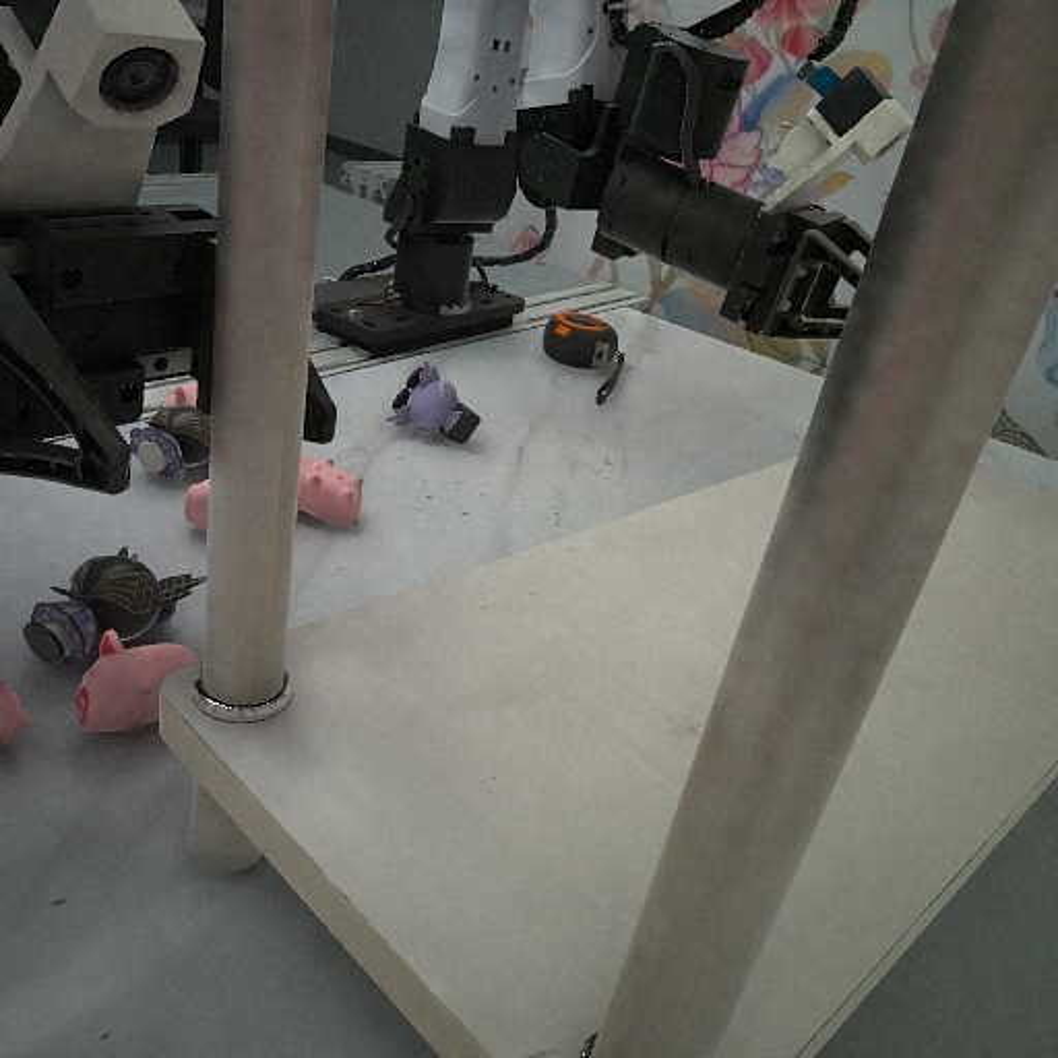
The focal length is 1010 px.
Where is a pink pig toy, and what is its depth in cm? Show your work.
Position in the image: (106, 691)
Endpoints: (108, 731), (151, 645)
Apparent span = sqrt((151 - 108)^2 + (731 - 645)^2) = 96 px
True span: about 3.4 cm
Distance from the camera = focal length * true span / apparent span = 1010 * 3.4 / 96 = 35.8 cm
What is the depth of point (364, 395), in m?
0.702
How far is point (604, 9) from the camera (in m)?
0.646
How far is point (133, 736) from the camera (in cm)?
37.3
